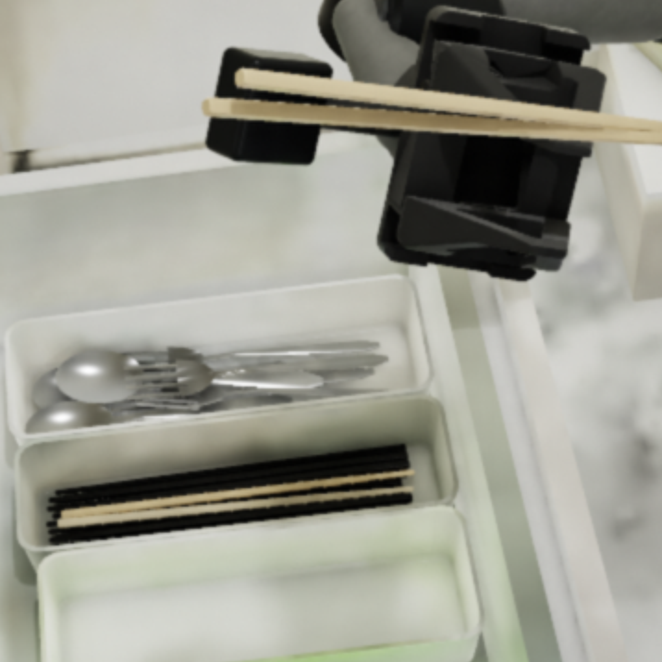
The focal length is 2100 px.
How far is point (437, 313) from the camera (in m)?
1.304
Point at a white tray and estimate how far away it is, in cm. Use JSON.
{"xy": [126, 649], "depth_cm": 130.0}
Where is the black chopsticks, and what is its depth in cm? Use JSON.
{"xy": [195, 522], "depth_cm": 134.4}
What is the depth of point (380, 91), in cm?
63.0
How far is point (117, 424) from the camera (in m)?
1.349
